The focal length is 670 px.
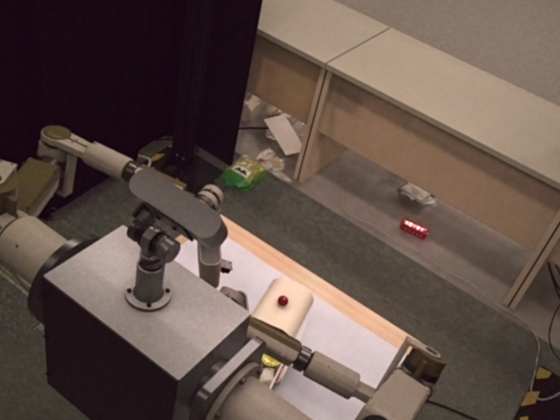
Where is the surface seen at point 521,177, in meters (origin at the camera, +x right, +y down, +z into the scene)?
(0.984, -0.131, 2.739)

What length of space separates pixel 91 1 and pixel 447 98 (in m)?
1.54

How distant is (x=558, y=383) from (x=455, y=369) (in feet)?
1.35

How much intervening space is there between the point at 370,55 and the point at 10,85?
5.222ft

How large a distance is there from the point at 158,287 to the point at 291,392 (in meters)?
0.84

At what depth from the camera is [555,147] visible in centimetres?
281.6

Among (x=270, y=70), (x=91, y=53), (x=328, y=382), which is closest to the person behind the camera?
(x=328, y=382)

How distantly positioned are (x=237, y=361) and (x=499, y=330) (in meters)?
2.22

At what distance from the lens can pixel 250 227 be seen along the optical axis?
3.10m

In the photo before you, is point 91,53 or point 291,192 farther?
point 291,192

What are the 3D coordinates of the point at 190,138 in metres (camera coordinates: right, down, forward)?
(-0.420, -0.338, 3.168)

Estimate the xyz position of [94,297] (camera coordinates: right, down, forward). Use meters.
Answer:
(-0.269, 0.128, 0.975)

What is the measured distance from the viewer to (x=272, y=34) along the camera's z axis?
122.42 inches

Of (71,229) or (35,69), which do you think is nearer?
(35,69)

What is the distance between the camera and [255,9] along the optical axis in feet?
9.65

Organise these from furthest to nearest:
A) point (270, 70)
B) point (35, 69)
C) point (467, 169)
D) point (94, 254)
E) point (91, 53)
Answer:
point (270, 70) → point (467, 169) → point (91, 53) → point (35, 69) → point (94, 254)

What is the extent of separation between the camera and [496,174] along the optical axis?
110.18 inches

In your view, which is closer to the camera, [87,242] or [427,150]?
[87,242]

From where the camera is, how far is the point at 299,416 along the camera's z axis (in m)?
0.95

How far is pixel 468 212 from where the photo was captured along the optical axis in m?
2.96

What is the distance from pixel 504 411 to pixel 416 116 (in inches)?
49.10

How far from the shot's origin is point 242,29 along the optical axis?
3011 millimetres

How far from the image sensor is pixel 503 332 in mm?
2903
